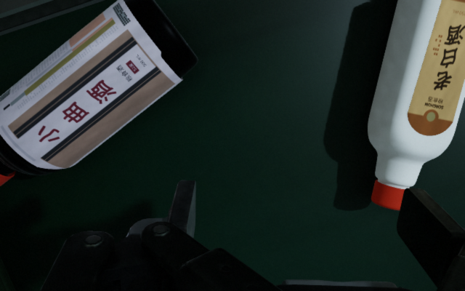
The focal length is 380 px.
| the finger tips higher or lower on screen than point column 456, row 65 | lower |
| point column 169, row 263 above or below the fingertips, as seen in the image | below |
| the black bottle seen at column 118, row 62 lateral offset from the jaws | 10.5 cm left |
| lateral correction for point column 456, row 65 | right |
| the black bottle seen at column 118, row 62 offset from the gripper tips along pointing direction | 11.1 cm |
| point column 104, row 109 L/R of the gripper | left |
